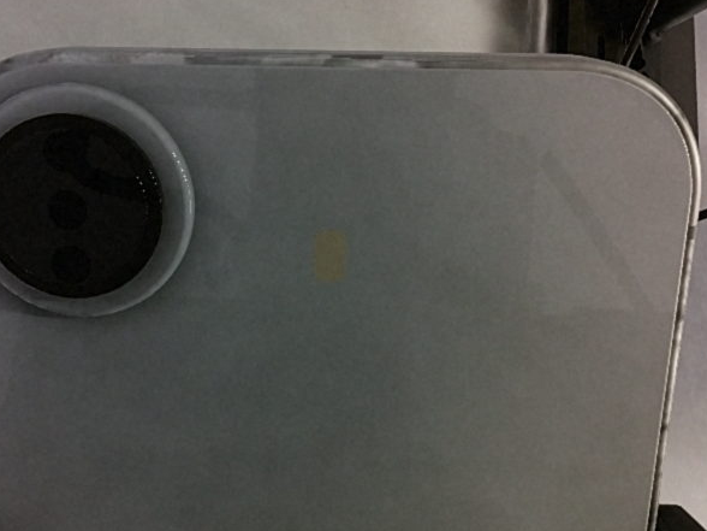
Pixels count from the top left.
Estimate the distance between the camera and the surface at column 443, row 361. (Unit: cm) Number only.
=> 8.7
What's the depth to the surface at column 379, row 224? (Unit: cm) Number only.
=> 8.3
depth of the surface at column 486, row 239
(Unit: cm) Number only.
=> 8.3
Next, the distance between the surface at column 420, row 243 and the surface at column 486, row 239. (Unit: cm) Number only.
=> 0.6
is the surface at column 420, row 243 closer than 4 cm to the camera
True or false?
=> False
So how far away from us is the surface at column 654, row 254 in this picture? (Unit: cm) Number only.
=> 8.4
How far from the camera would you say the surface at column 541, row 130 is? (Unit: cm) Number only.
=> 8.1
